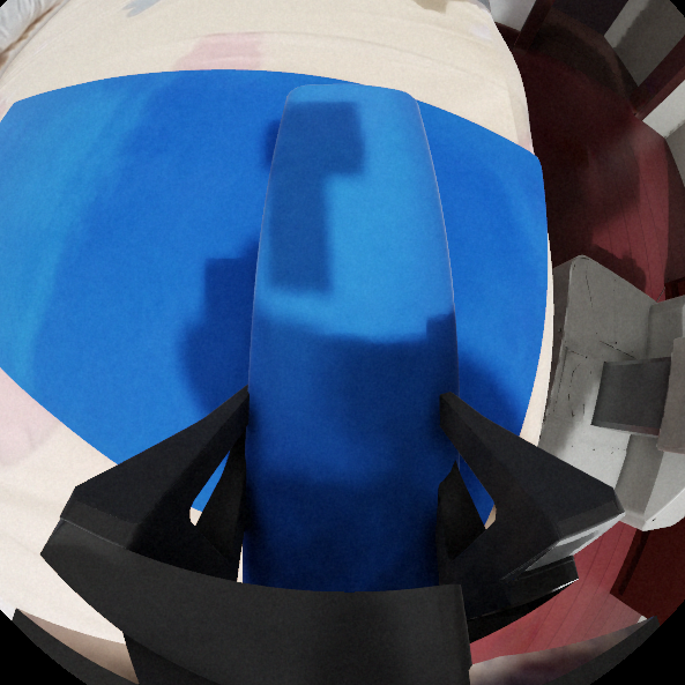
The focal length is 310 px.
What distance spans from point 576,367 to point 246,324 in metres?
0.547

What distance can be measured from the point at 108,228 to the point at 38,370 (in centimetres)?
11.6

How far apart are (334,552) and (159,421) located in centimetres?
11.9

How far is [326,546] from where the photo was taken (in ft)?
0.279

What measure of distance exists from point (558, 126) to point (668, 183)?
2.657 feet

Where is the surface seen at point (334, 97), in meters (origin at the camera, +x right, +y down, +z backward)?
(-0.003, -0.103, -0.103)

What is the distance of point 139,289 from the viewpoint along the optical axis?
0.154m

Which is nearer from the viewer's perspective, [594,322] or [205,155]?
[205,155]

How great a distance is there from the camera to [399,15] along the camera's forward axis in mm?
189

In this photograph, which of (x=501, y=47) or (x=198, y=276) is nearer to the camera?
(x=198, y=276)

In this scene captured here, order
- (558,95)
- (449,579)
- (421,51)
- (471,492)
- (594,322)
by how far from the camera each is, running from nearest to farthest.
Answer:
1. (449,579)
2. (471,492)
3. (421,51)
4. (594,322)
5. (558,95)

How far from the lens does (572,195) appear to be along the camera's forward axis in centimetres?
73.0

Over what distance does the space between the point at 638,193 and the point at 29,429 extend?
1.699 meters

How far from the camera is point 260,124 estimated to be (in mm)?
164

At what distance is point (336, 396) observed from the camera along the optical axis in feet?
0.295

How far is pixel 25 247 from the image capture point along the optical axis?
0.154 metres

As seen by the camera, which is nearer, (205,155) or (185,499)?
(185,499)

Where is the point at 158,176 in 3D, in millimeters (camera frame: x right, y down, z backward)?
(-123, -107, -160)

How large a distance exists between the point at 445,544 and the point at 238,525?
2.53 inches

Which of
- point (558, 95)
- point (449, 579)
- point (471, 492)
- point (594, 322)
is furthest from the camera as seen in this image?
point (558, 95)

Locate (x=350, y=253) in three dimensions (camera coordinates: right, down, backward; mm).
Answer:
(3, -28, -94)

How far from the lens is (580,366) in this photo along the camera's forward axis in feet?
1.450

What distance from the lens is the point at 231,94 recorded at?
16.6cm
